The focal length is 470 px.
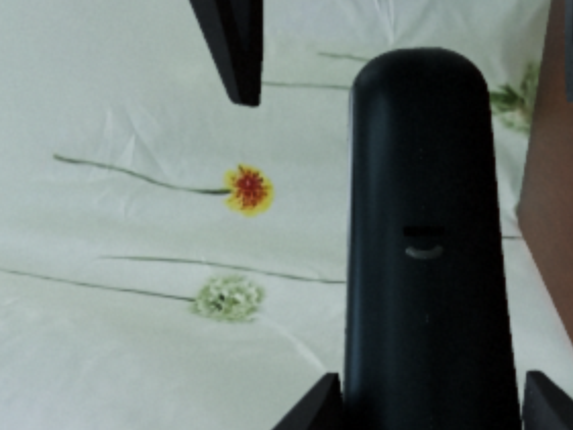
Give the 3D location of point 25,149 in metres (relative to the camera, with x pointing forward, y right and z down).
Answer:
(0.702, -0.288, -0.073)

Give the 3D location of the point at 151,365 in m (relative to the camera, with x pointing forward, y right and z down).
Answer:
(0.375, -0.084, 0.113)

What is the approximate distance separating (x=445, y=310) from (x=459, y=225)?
2.2 cm

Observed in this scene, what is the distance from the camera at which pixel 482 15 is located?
529 mm

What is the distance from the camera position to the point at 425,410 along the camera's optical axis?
0.09 meters

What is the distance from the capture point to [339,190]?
61.0 centimetres

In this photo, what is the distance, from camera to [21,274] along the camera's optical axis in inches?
22.26

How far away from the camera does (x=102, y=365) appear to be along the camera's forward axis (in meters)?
0.37

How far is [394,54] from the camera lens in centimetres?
13.7

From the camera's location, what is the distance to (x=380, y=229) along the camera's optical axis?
116mm

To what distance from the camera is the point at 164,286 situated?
1.767 ft

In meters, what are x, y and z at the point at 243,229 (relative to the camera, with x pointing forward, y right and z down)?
(0.598, -0.031, 0.021)

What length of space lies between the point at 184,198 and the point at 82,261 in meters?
0.13

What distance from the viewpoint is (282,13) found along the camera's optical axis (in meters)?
0.57
